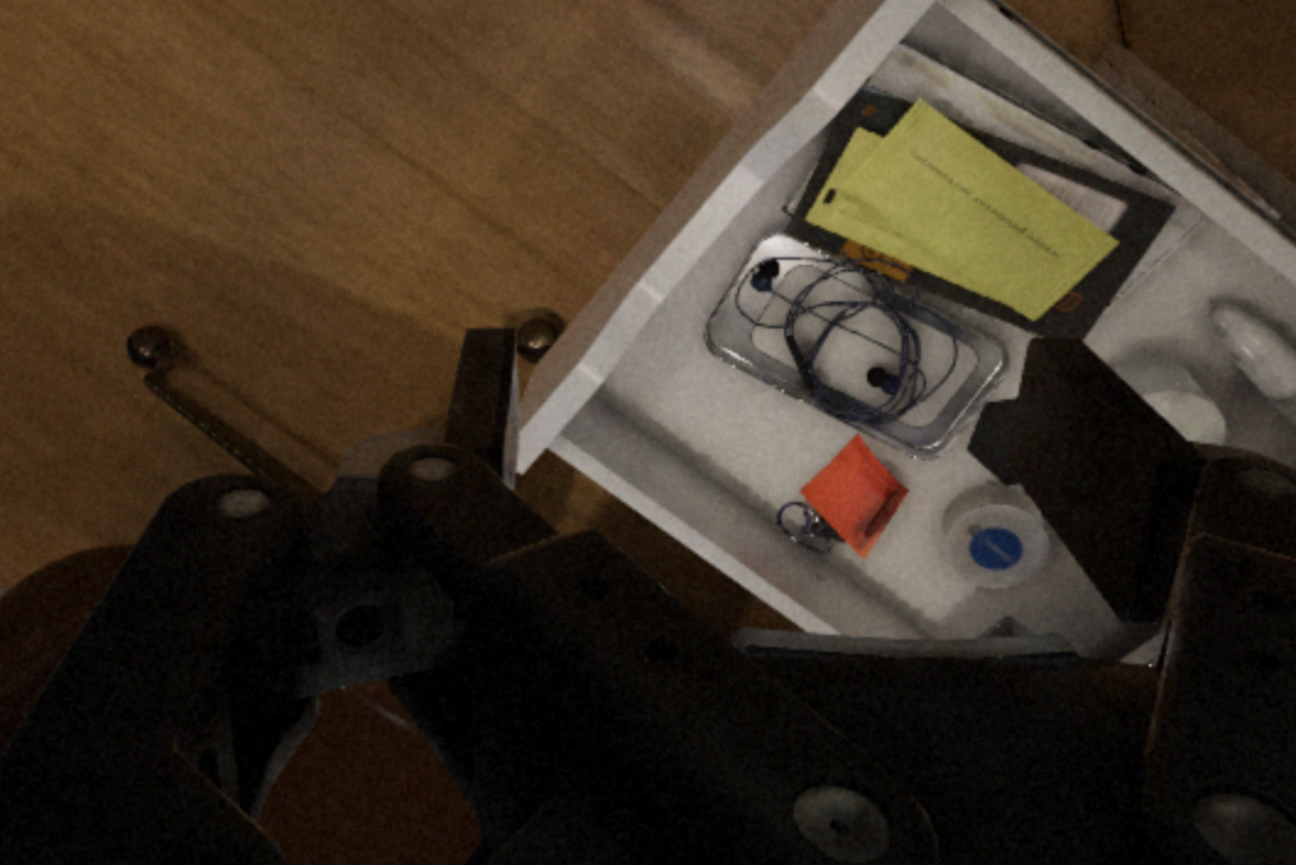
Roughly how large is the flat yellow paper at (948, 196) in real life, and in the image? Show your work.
Actual size ≈ 12.8 cm
Opposite edges: (877, 145), (1072, 286)
Size in pixels = √((1072 − 877)² + (286 − 145)²) = 241 px
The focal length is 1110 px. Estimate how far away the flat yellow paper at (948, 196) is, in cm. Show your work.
Distance from the camera = focal length × actual size / size in pixels = 1110 × 12.8 / 241 = 59.0 cm
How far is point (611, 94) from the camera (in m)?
1.212
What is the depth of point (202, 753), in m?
0.087
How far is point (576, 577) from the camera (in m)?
0.091
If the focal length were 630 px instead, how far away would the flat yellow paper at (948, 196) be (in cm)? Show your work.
Distance from the camera = focal length × actual size / size in pixels = 630 × 12.8 / 241 = 33.5 cm
